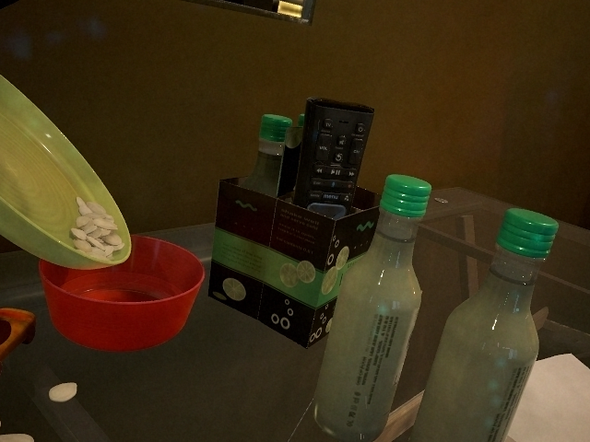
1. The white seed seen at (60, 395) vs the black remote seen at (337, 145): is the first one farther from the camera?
no
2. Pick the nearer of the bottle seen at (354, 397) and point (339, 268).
the bottle seen at (354, 397)
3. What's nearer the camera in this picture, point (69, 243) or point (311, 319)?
point (69, 243)
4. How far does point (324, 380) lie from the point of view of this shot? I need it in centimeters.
around 33.0 centimetres
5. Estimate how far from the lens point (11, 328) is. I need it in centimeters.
around 35.0 centimetres
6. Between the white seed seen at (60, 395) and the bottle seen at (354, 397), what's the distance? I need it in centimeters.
around 17.7 centimetres
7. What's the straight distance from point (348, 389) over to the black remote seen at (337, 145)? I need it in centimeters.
around 17.7 centimetres
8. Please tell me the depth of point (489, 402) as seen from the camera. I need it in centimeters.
around 27.7 centimetres
